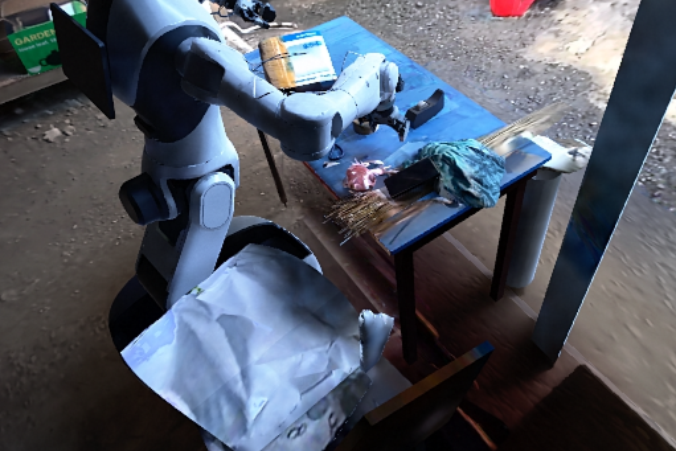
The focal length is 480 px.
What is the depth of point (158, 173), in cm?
133.9
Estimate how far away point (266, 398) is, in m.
1.23
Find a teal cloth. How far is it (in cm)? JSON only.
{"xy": [470, 179], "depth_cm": 134.6}
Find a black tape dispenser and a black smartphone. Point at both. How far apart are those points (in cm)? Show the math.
Black tape dispenser: pixel (420, 114), depth ≈ 155.8 cm
Black smartphone: pixel (405, 181), depth ≈ 136.4 cm
Offset in the image plane ≈ 23.6 cm
Depth offset = 155.8 − 136.4 = 19.4 cm
Total distance = √(offset in the image plane² + depth offset²) = √(23.6² + 19.4²) = 30.6 cm
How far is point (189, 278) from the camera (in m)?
1.53
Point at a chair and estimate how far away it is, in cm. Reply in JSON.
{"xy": [404, 417], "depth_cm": 102.9}
